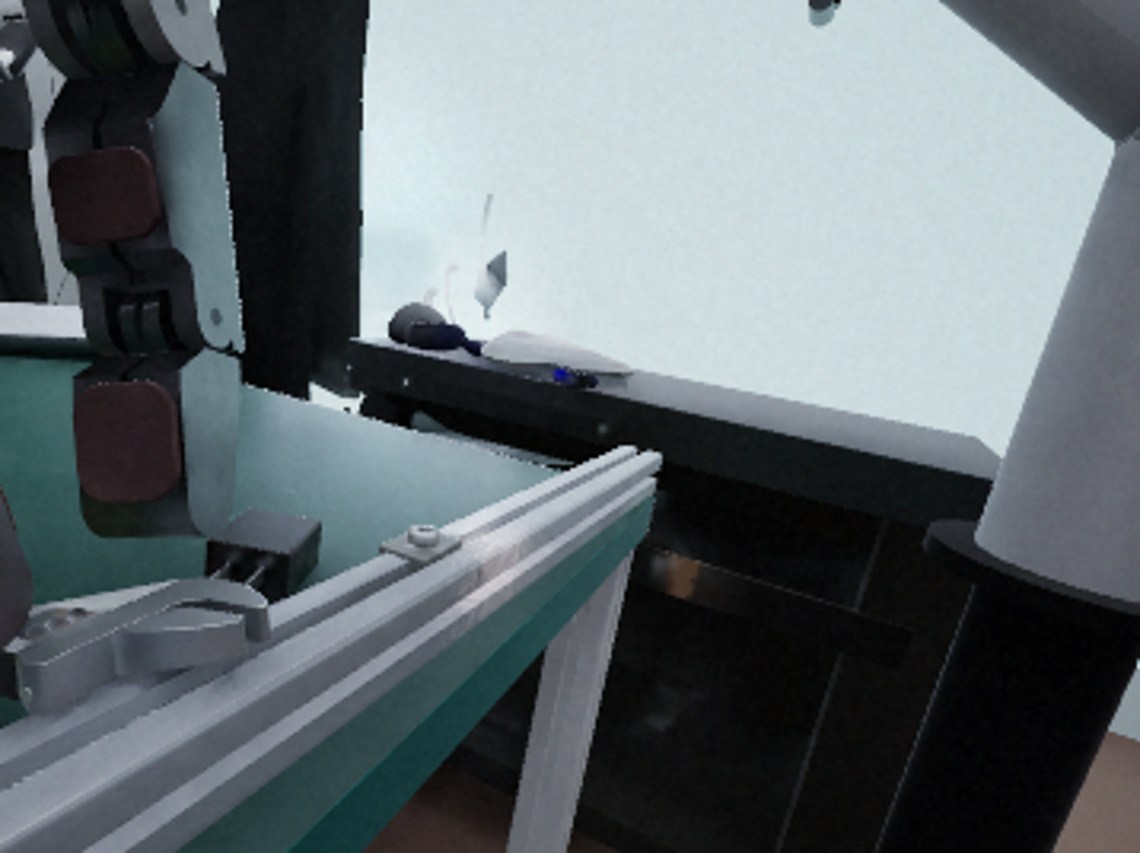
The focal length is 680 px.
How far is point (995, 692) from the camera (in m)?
0.481
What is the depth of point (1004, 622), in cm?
47.7
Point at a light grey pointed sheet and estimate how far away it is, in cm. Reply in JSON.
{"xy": [577, 358], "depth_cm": 99.9}
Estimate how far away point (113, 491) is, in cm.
18.0
